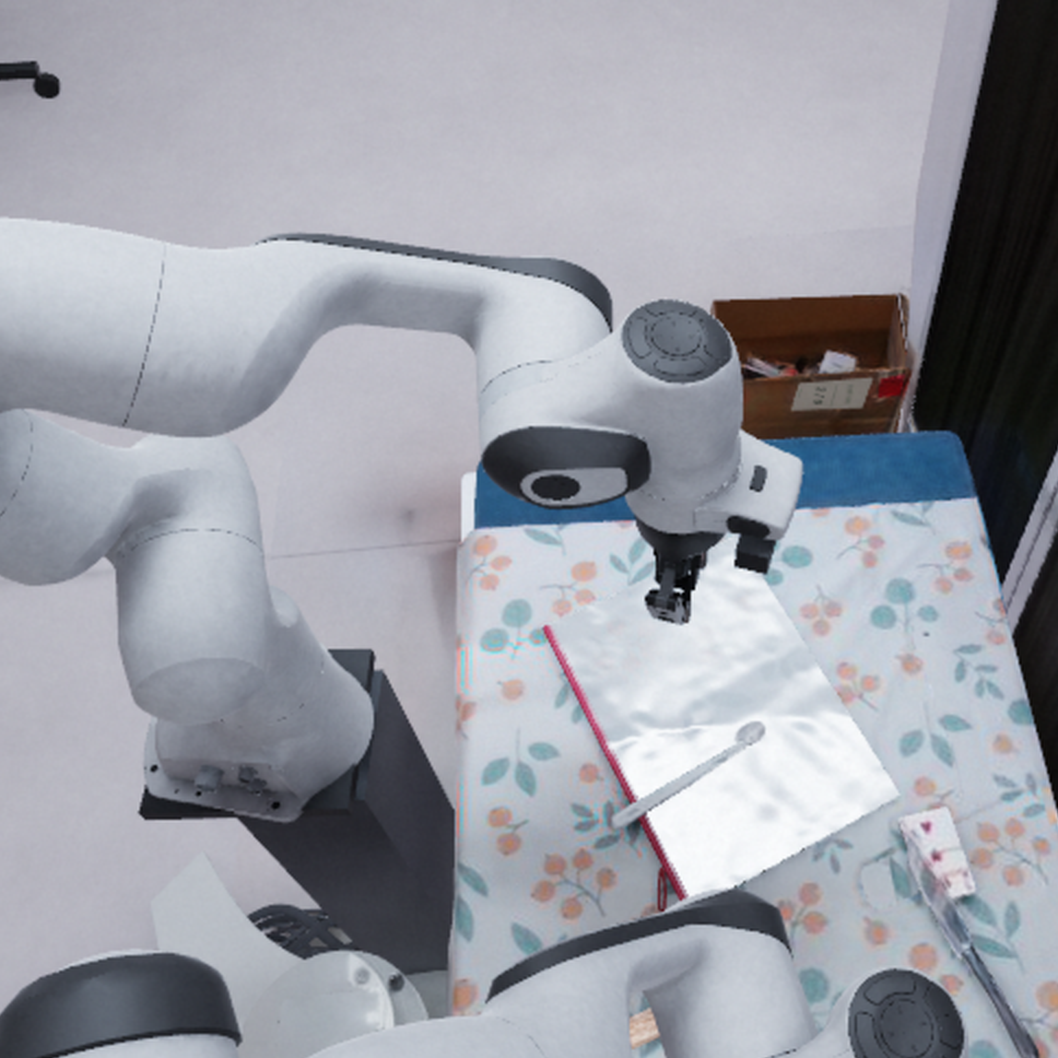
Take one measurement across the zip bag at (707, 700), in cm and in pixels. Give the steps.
Physical span ≈ 33.3 cm
Edges: (648, 577), (783, 860)
Span in the image = √((783 − 648)² + (860 − 577)²) = 314 px
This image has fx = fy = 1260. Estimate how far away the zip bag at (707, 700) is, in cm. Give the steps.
Depth = focal length × physical span ÷ span in the image = 1260 × 33.3 ÷ 314 = 133.6 cm
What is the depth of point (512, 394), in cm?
81.7
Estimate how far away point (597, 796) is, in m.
1.25
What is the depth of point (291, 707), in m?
1.14
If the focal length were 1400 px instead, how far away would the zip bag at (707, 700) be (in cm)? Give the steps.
Depth = focal length × physical span ÷ span in the image = 1400 × 33.3 ÷ 314 = 148.5 cm
